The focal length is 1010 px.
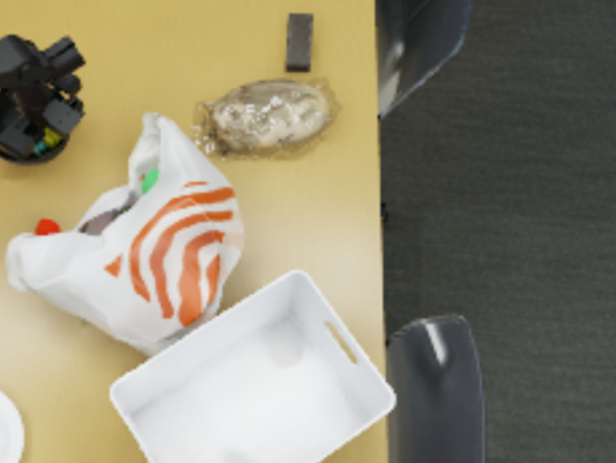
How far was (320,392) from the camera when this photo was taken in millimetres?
1770

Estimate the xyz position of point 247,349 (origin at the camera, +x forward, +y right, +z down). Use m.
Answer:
(1.798, -0.107, 0.210)

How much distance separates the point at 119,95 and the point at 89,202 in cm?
23.8

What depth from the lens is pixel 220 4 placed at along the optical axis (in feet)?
6.910

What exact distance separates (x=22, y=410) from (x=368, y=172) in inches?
30.35

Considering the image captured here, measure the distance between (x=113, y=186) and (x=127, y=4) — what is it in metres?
0.418

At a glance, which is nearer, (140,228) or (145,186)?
(140,228)

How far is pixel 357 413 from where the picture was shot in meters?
1.756

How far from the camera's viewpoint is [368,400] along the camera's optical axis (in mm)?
1698

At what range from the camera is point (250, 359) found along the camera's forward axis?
5.871 feet

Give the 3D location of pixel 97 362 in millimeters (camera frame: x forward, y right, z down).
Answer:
(1779, -370, 231)

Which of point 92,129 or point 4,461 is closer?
point 4,461

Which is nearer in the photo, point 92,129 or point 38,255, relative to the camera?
point 38,255

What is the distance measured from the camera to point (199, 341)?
167.4cm

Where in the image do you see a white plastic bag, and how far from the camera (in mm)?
[162, 263], 1702 mm

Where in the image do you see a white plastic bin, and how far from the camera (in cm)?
(228, 418), 174.4 cm

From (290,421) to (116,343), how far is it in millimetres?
339

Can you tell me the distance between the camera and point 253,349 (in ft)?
5.899

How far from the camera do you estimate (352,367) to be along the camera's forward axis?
168.9 cm
